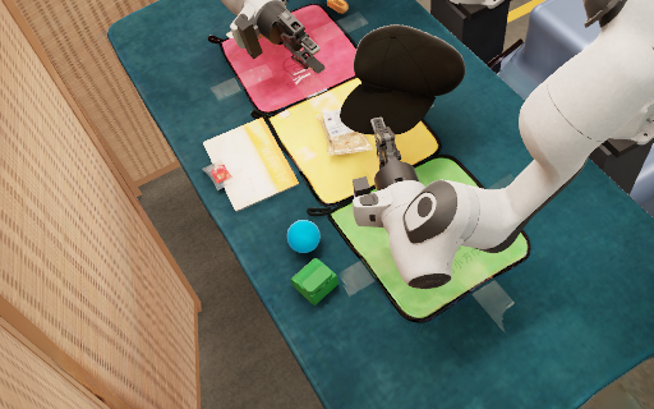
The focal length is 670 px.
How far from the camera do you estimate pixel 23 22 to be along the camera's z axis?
115.1cm

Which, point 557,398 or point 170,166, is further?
point 170,166

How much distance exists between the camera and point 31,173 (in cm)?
109.6

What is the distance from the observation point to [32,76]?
1158 mm

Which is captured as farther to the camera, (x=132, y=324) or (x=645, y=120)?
(x=132, y=324)

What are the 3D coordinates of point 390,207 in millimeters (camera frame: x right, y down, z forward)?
(105, 5, 1111)

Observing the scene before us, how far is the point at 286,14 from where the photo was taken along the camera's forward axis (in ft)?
4.440

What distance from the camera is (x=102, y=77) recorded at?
1933mm

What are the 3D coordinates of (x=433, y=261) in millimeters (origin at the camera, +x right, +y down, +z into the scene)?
(164, 87, 1030)

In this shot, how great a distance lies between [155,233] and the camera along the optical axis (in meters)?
1.732

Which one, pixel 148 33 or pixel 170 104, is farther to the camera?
pixel 148 33

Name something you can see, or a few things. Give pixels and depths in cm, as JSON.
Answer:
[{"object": "black cap", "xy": [394, 86], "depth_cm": 127.8}, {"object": "blue ball", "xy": [305, 231], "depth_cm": 126.7}, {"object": "green toy block", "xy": [319, 283], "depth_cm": 121.5}, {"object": "red wrapped candy", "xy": [222, 180], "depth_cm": 141.7}]

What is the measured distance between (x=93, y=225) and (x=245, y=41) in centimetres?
49.0

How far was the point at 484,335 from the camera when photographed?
1181mm

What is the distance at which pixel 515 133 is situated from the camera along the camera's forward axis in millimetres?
1418

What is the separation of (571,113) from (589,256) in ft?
1.630

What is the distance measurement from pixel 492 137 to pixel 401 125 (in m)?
0.270

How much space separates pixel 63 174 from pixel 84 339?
301mm
